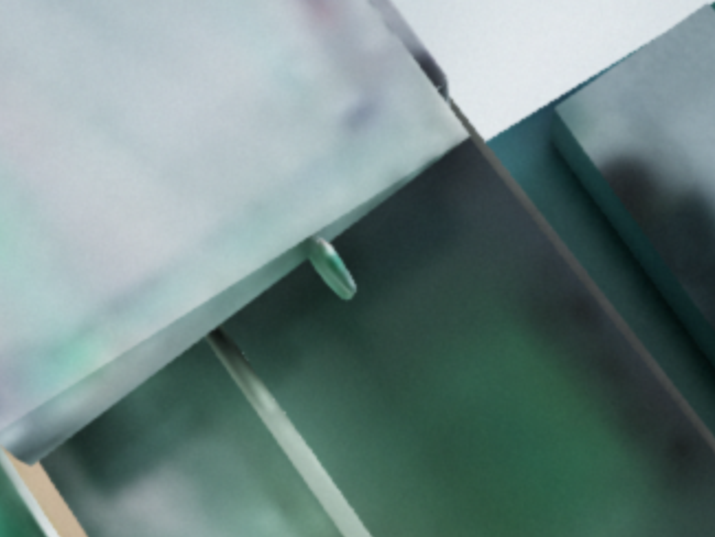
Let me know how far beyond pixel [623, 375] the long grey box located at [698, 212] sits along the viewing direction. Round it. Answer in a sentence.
The long grey box located at [698, 212] sits deeper in the scene than pixel [623, 375], by 0.28 meters.
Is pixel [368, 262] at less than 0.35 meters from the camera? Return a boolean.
false
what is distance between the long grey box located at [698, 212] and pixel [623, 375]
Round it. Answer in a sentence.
Pixel [623, 375] lies at a distance from the long grey box located at [698, 212] of about 0.31 meters.
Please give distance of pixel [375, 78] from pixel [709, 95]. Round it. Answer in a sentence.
Measured point to point, pixel [375, 78] and pixel [709, 95] are 0.41 meters apart.
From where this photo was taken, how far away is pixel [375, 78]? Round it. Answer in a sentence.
Pixel [375, 78] is at a depth of 0.69 meters.
